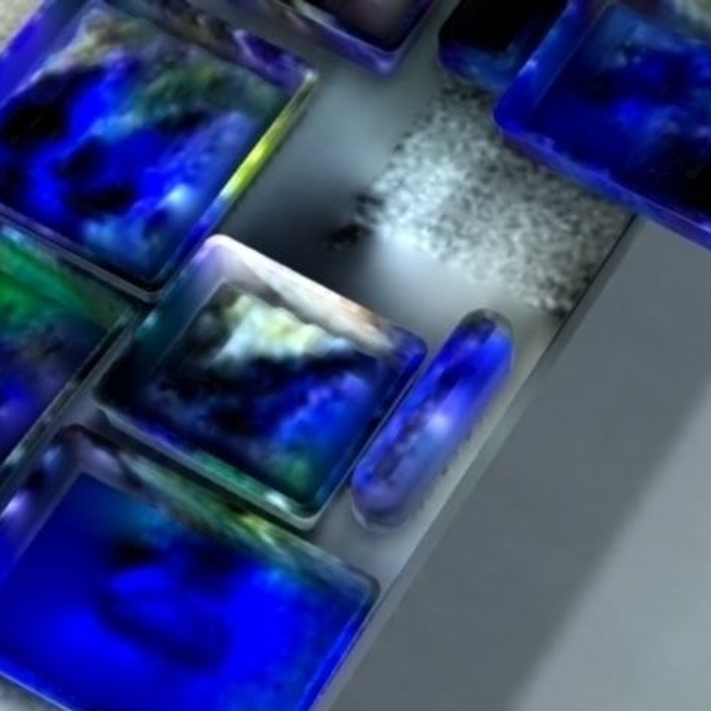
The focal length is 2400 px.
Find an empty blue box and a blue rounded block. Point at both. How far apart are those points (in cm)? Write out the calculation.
Empty blue box: pixel (263, 628), depth ≈ 87.6 cm
Blue rounded block: pixel (485, 334), depth ≈ 90.4 cm
Difference across the image ≈ 13.6 cm
Depth difference = 90.4 - 87.6 = 2.8 cm
Total distance = √(difference across the image² + depth difference²) = √(13.6² + 2.8²) = 13.9 cm
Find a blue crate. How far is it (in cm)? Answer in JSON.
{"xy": [32, 260], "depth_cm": 93.6}
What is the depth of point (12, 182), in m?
0.959
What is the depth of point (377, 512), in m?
0.877
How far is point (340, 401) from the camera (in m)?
0.903
